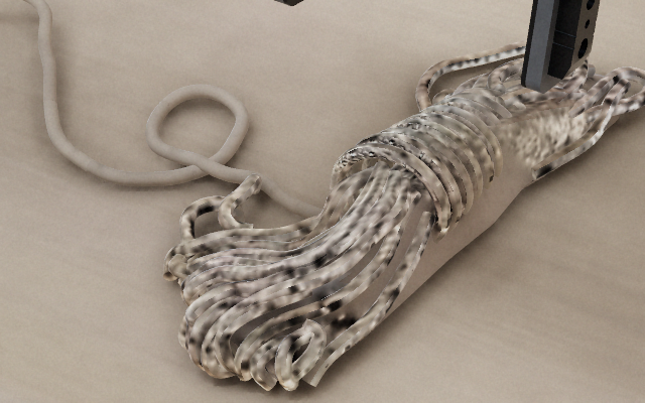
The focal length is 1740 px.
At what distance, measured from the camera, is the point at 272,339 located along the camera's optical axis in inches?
20.74

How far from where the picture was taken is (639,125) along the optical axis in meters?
0.63

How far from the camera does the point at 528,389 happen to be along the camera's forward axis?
524mm

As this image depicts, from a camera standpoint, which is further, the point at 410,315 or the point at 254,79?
the point at 254,79

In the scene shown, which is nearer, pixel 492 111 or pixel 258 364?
pixel 258 364

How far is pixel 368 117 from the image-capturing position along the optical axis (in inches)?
24.85

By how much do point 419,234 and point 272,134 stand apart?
9.5 cm

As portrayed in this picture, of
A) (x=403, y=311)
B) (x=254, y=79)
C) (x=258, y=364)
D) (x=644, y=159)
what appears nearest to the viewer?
(x=258, y=364)

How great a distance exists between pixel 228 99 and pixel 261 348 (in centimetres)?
13.8

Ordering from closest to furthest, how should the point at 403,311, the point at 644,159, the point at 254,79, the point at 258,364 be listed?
the point at 258,364, the point at 403,311, the point at 644,159, the point at 254,79

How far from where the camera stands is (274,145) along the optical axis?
0.62 m

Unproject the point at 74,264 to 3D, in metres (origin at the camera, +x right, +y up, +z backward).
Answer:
(-0.082, -0.021, -0.570)

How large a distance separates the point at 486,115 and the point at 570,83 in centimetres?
4.4

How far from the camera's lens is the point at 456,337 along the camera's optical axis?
542 mm

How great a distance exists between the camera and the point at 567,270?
56.6 centimetres

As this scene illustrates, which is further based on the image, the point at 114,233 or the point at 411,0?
the point at 411,0

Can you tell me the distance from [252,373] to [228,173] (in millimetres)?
99

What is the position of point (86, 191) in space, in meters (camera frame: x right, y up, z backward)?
(-0.082, 0.003, -0.599)

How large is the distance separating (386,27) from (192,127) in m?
0.10

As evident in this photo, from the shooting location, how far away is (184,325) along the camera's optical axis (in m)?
0.53

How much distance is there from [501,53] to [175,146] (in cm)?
12.9

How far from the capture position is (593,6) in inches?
20.26

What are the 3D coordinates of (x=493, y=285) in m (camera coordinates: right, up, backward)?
(0.055, -0.027, -0.561)
